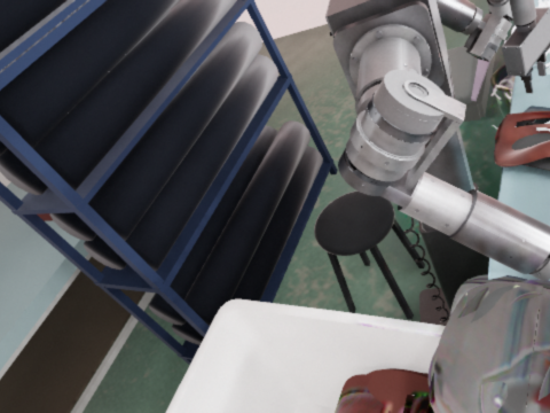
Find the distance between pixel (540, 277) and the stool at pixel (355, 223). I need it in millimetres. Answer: 1076 mm
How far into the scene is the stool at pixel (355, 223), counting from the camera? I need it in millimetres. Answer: 1760 mm
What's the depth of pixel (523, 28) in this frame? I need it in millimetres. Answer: 1086 mm
